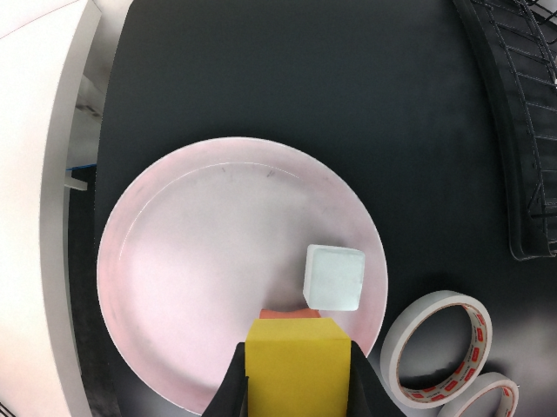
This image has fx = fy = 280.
1. Depth reading at the tape roll at column 389, row 355?
about 15.8 centimetres
2. Please tell me the depth of the white cube at column 325, row 270 as seen from the camera.
about 13.9 centimetres
3. What's the camera's distance to the black dish rack at column 546, row 215?
about 14.2 centimetres
4. Tell me the distance from the camera to the point at column 322, row 389.
about 7.9 centimetres
5. how far is the tape roll at column 389, row 355 from the point at column 266, row 198 in real life
about 13.2 centimetres
6. Find the depth of the point at column 446, row 142.
about 18.5 centimetres
7. From the camera, how far is the point at column 431, row 413?
about 16.8 centimetres
8. How far is it from the black dish rack at column 546, row 215 over to the point at column 143, row 149?
about 30.2 centimetres
